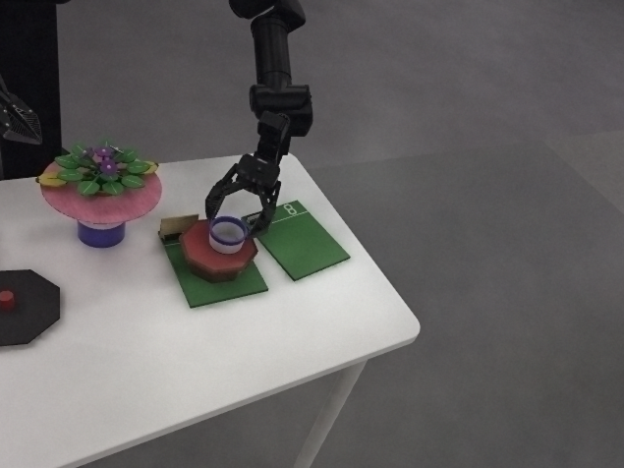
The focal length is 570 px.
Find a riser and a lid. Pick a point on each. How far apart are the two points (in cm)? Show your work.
Riser: at (212, 261), depth ≈ 103.2 cm
Lid: at (36, 308), depth ≈ 91.6 cm
Offset in the image plane ≈ 26.4 cm
Depth offset = 103.2 − 91.6 = 11.6 cm
Distance = √(offset in the image plane² + depth offset²) = √(26.4² + 11.6²) = 28.8 cm
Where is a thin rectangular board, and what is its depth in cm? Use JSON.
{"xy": [173, 225], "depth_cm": 109.4}
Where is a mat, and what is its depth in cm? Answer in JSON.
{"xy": [211, 293], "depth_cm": 104.2}
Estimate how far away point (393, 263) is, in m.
2.450
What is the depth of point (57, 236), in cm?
104.4
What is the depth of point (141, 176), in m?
1.049
